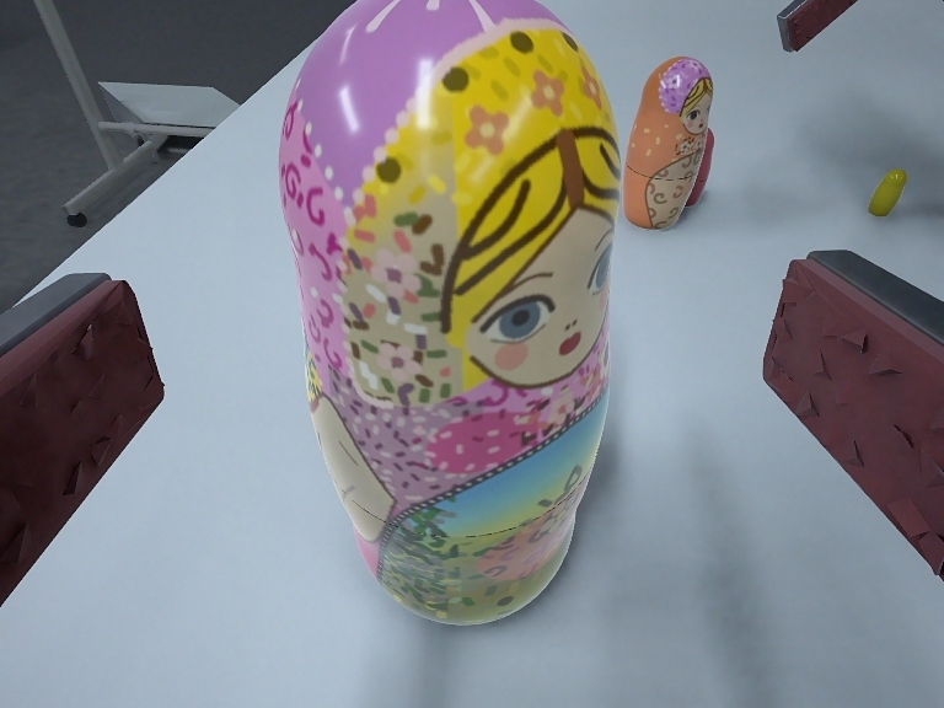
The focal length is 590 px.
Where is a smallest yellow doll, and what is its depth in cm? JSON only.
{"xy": [883, 196], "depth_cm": 35.3}
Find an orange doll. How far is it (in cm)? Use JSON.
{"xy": [680, 138], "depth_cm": 31.1}
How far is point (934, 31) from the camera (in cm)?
62.2
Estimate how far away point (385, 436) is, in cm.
12.0
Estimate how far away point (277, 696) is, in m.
0.177
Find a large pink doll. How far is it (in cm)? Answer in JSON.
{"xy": [427, 289], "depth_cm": 9.5}
